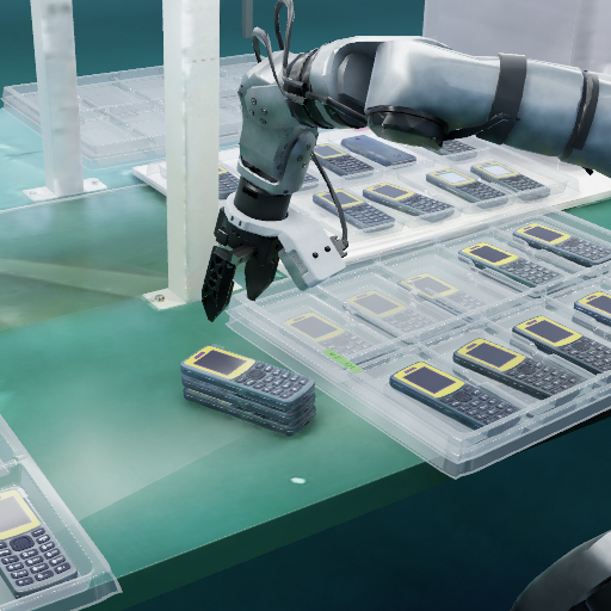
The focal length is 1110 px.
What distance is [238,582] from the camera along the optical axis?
1922 millimetres

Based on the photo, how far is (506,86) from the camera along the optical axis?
2.588 feet

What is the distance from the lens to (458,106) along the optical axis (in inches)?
31.29

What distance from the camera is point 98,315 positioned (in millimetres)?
1184

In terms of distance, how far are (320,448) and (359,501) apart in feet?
0.217

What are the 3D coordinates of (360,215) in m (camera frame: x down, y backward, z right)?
(-0.112, -1.390, 0.069)

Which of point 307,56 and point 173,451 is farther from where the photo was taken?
point 173,451

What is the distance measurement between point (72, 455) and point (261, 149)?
0.308 metres

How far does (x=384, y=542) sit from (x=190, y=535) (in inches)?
48.46

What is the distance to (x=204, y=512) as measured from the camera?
88.5 centimetres

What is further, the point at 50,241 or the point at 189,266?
the point at 50,241

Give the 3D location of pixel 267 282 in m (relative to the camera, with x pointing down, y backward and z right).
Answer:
(-0.022, -1.074, -0.036)

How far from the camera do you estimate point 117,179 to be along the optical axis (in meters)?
1.552

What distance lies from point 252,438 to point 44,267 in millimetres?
428

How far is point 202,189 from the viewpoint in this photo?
1.167 m

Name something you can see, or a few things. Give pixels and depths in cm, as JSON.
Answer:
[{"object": "phone", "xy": [458, 183], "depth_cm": 150.5}, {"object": "metal upright post", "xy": [197, 26], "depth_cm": 109.1}, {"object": "clear blister tray", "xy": [493, 455], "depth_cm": 96.0}]

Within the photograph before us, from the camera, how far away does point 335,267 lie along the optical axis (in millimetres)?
990

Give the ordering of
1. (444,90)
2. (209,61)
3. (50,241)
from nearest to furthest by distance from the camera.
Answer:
(444,90)
(209,61)
(50,241)
